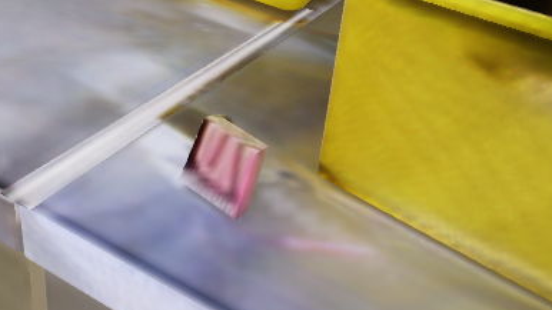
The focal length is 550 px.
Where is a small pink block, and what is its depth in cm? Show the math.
Location: (233, 172)
Endpoints: (210, 202), (240, 128)
Size in pixels = √((240 - 210)² + (202 - 128)²) = 80 px
Real size ≈ 4.5 cm
Distance from the camera = focal length · real size / size in pixels = 550 · 4.5 / 80 = 30.9 cm
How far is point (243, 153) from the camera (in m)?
0.295
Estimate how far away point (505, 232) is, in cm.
27.5
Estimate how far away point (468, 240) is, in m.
0.291
